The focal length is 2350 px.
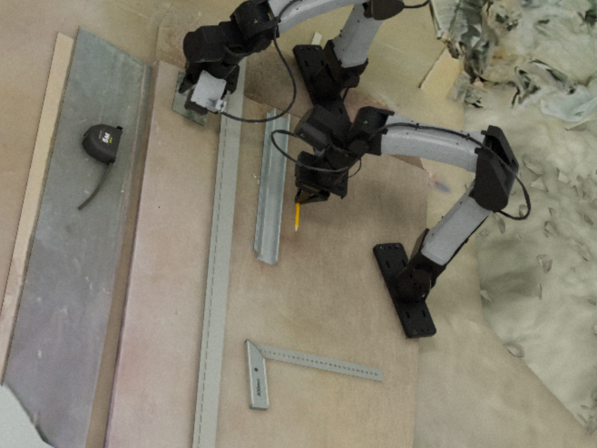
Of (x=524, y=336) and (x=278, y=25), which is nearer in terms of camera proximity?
(x=278, y=25)

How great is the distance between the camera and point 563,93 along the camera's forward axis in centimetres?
503.4

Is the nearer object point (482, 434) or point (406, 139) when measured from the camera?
point (406, 139)

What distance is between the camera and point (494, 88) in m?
4.998

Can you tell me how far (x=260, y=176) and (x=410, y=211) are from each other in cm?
34.9

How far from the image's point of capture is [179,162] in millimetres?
4392

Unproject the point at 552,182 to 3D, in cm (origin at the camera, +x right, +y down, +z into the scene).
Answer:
(52.6, -8.5, 486.8)

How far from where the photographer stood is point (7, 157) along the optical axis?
424.5cm

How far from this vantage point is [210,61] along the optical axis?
14.134ft

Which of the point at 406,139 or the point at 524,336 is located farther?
the point at 524,336

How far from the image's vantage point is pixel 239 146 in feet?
14.659

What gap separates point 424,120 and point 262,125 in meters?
0.465

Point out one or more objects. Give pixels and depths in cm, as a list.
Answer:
- long light-grey bar [211, 347]: 419.3 cm
- grey profile [267, 221]: 443.5 cm
- long grey board [49, 391]: 403.3 cm
- grey debris [471, 22]: 504.8 cm
- long light-tan strip [2, 355]: 402.0 cm
- black tape measure [102, 150]: 431.9 cm

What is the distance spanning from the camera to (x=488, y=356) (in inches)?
182.75

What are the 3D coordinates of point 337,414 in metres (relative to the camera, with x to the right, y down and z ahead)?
(0.072, 0.349, 4.298)

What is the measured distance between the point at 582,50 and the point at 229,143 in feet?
3.559

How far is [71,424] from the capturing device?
4025mm

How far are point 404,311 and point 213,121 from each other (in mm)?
512
